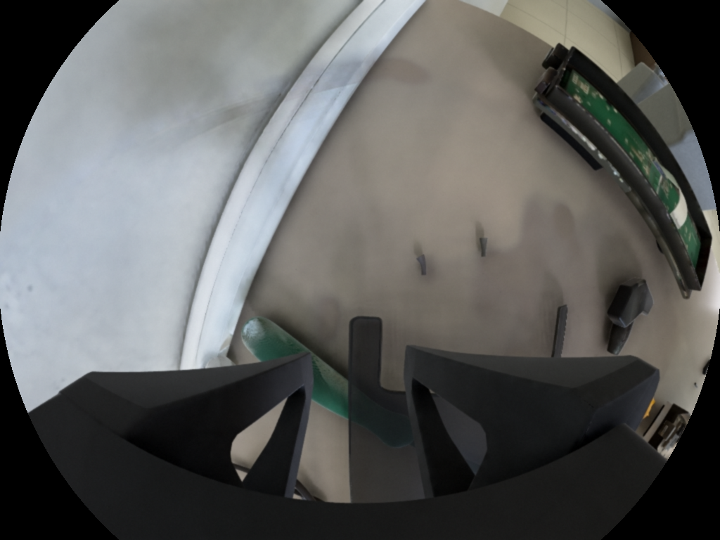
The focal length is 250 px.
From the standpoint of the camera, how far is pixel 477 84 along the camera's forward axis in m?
0.11

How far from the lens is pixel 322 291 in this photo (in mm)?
130

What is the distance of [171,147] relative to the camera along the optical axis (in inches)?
3.05

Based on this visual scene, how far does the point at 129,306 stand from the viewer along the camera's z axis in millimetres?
89

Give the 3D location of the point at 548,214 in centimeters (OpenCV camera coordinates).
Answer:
(10.1, -3.0, 10.5)

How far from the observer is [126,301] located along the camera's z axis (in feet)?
0.28

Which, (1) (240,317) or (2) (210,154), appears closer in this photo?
(2) (210,154)

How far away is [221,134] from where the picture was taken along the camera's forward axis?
10.1cm

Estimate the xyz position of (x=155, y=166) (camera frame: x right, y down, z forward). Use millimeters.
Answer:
(-88, -45, 75)

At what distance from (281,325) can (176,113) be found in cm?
12.2

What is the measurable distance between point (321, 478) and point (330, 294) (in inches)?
5.79

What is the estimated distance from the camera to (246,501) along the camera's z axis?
10 mm

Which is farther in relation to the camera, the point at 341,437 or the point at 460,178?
the point at 341,437

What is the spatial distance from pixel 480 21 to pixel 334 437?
0.30m

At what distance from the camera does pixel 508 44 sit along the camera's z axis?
9.7cm

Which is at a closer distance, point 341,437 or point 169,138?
point 169,138

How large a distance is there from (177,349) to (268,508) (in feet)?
0.61
